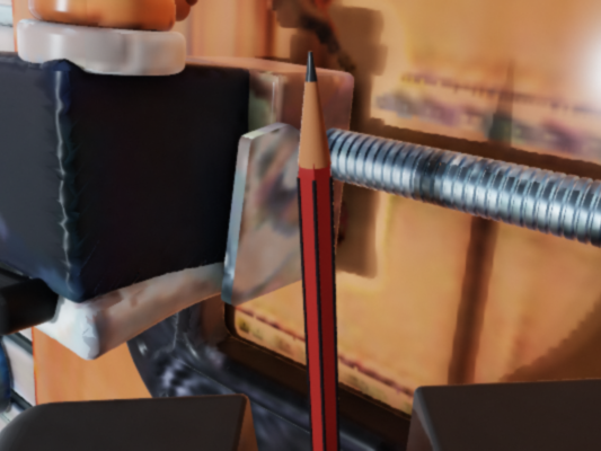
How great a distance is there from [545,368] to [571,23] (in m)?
0.08

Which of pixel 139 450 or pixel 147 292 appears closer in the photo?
pixel 139 450

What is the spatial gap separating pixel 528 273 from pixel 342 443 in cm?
7.4

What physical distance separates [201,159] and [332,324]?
2.10 inches

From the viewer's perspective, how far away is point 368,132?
0.17 m

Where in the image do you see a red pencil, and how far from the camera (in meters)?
(319, 169), 0.110 meters

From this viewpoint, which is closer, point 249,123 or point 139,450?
point 139,450

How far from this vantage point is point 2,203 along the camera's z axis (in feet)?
0.45

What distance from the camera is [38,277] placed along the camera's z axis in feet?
0.43

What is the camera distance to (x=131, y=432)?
0.05m

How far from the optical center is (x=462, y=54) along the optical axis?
15.2 centimetres

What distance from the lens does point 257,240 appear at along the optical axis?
0.15 meters

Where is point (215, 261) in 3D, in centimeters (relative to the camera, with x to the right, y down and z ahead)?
(-2.1, 0.9, 15.4)

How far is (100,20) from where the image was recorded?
118 mm

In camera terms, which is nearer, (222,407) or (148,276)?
(222,407)

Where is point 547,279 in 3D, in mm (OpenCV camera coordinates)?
(61, 13, 148)

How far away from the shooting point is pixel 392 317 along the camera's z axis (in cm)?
18.1
